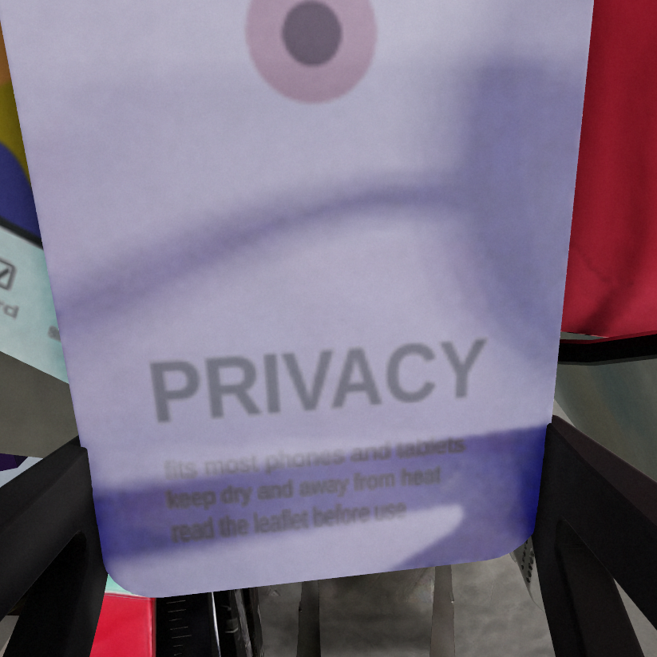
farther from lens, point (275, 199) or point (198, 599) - Point (198, 599)
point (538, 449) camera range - 9.0 cm
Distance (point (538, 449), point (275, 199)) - 4.9 cm
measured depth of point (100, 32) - 7.2 cm
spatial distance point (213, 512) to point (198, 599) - 114.9 cm
